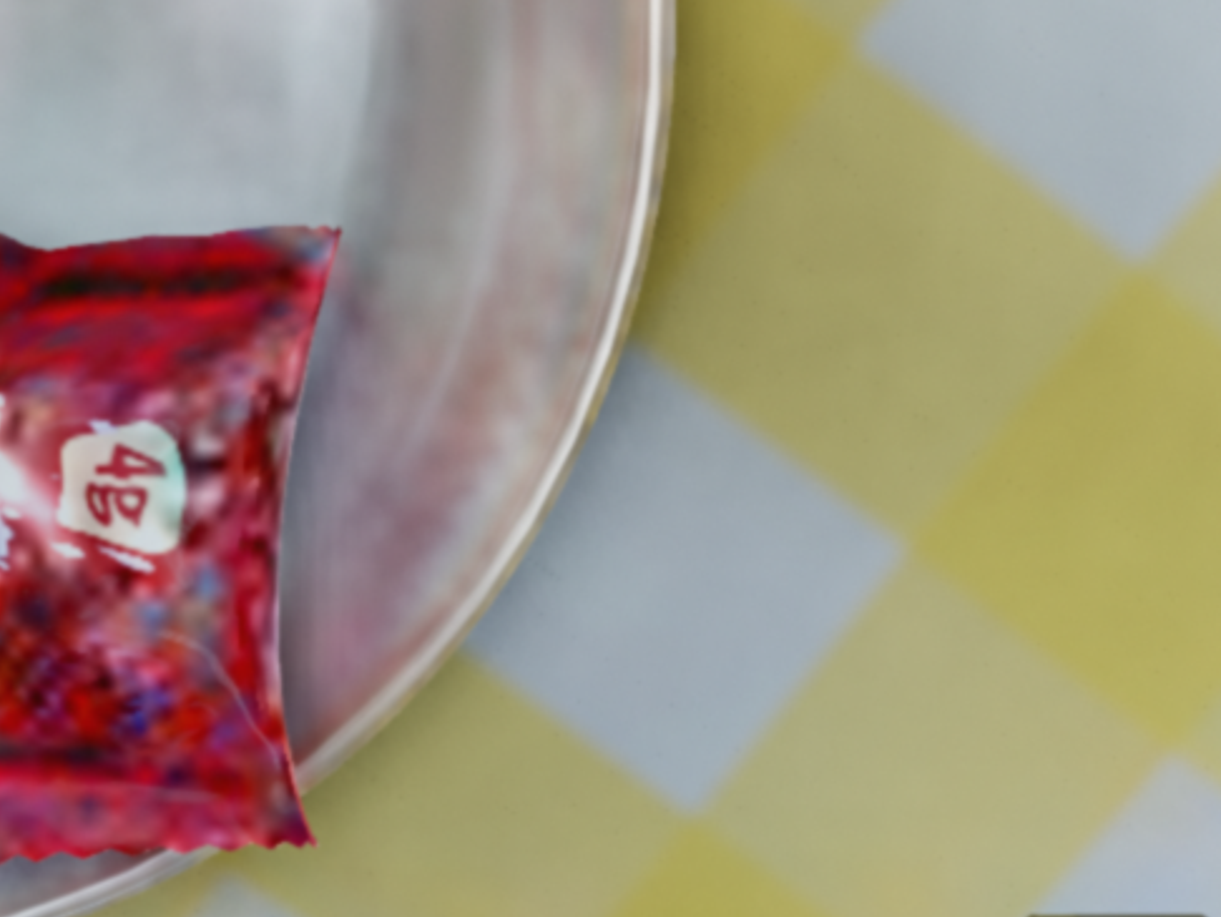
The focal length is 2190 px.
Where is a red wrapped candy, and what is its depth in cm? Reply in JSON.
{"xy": [159, 634], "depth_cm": 15.2}
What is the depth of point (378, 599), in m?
0.158
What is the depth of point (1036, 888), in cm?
17.7
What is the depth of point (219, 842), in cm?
15.5
